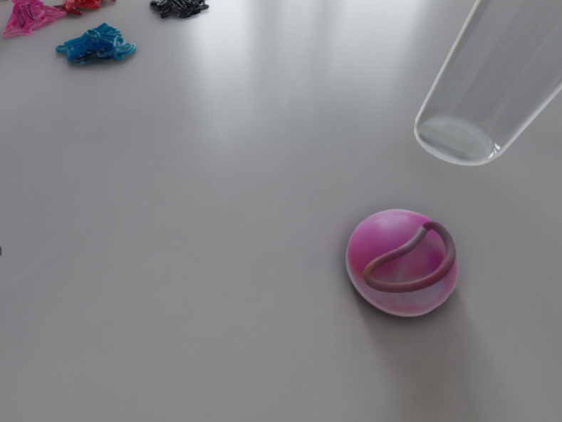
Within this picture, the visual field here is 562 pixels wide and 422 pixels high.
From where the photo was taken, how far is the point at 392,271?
116 mm

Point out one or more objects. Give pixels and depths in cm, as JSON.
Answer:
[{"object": "clear container", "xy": [519, 15], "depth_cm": 12.4}, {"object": "pink dome", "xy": [403, 257], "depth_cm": 11.6}]

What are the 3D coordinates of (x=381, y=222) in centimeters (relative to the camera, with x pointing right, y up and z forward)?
(4.6, -0.6, 12.8)

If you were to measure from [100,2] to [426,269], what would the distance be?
0.393 metres

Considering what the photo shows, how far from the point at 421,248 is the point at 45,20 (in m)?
0.385

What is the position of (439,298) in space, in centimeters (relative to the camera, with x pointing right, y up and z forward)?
(6.5, -3.6, 11.7)

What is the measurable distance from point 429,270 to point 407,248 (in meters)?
0.014

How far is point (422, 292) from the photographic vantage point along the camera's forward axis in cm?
11.4

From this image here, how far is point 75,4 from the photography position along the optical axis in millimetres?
300

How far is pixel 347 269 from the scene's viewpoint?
136 mm

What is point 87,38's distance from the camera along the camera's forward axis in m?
0.242

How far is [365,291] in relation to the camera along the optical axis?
12.5 cm

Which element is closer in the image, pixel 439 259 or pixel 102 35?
pixel 439 259

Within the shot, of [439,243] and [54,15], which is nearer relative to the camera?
[439,243]

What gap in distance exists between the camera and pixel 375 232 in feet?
0.413

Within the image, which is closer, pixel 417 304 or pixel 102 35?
pixel 417 304

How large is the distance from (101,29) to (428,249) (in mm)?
300

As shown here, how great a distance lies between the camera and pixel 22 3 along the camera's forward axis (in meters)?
0.283
